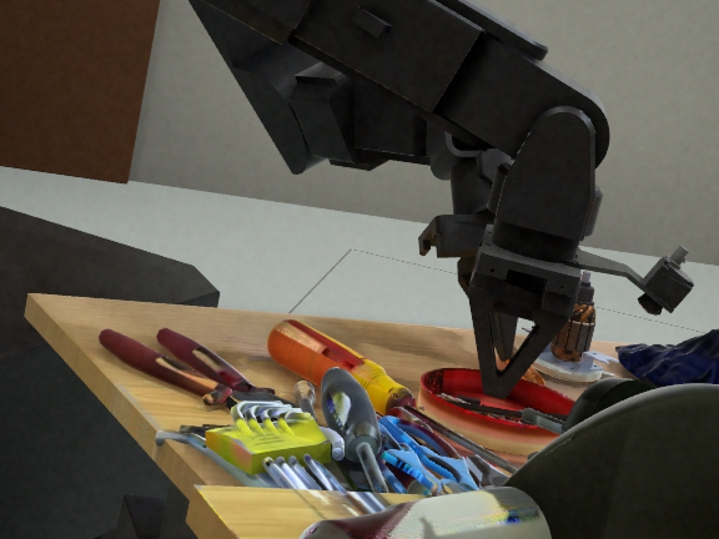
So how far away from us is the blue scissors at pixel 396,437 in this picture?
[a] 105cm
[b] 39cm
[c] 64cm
[a]

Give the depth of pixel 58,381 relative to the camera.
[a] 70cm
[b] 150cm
[b]

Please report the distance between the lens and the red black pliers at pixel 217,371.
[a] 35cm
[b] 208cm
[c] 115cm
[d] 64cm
[c]

